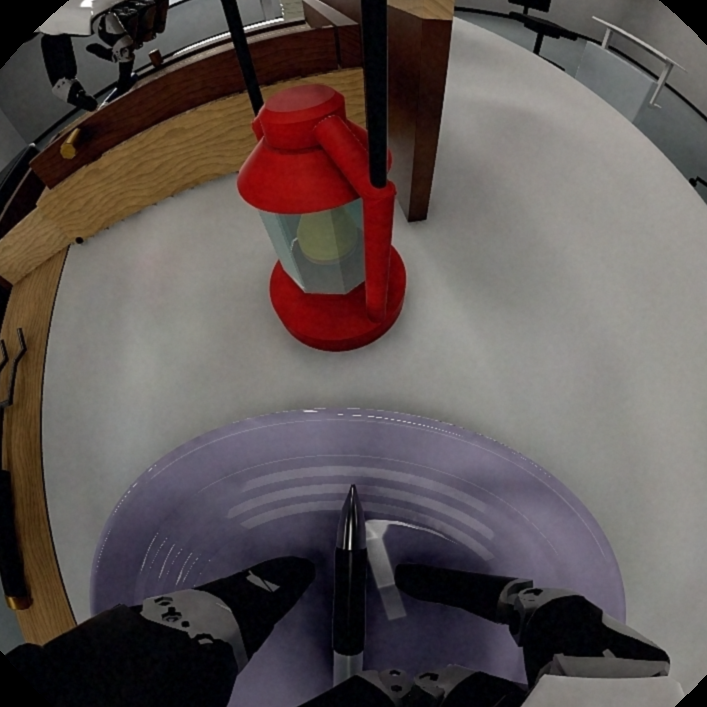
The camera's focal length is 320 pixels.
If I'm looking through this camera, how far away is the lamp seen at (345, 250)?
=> Approximately 87 mm
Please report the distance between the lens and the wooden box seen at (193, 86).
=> Approximately 116 mm
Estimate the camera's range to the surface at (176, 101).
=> Approximately 121 mm
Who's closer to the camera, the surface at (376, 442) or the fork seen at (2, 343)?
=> The surface at (376, 442)
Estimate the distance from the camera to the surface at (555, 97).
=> Approximately 214 mm
